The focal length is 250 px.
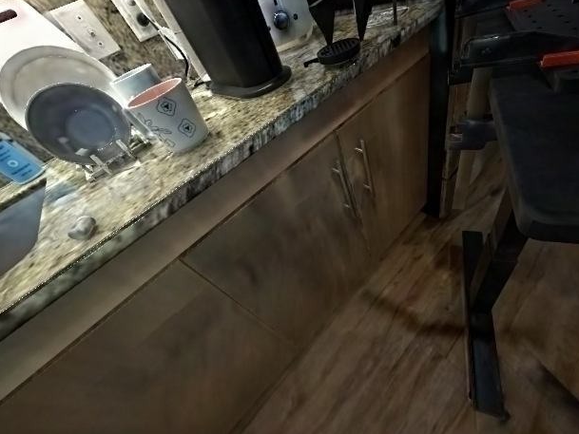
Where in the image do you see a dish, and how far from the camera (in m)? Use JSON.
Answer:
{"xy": [62, 119], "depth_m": 0.518}

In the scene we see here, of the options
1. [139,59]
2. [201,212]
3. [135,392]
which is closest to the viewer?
[201,212]

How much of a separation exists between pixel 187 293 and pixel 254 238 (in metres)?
0.163

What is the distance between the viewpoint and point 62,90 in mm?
487

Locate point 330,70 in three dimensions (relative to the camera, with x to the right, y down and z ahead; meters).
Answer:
(0.090, -0.301, 0.483)

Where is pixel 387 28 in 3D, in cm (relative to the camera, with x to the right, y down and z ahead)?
(23.6, -44.7, 53.6)

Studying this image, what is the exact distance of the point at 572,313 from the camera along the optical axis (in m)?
0.712

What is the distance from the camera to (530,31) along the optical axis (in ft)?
0.655

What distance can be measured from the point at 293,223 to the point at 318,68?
13.85 inches

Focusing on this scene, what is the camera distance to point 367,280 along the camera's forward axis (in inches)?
42.37

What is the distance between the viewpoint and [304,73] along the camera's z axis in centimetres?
52.5

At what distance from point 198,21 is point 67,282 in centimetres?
49.9

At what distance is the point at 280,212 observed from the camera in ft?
1.847

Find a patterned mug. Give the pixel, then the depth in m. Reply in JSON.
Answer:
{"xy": [166, 122], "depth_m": 0.421}

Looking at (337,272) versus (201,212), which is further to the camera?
(337,272)

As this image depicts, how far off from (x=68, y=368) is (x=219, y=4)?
648 millimetres

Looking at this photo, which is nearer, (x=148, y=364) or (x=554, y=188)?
(x=554, y=188)

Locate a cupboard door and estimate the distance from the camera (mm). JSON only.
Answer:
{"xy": [319, 234], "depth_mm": 683}

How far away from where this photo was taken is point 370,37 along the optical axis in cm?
53.3

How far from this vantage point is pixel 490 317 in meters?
0.733
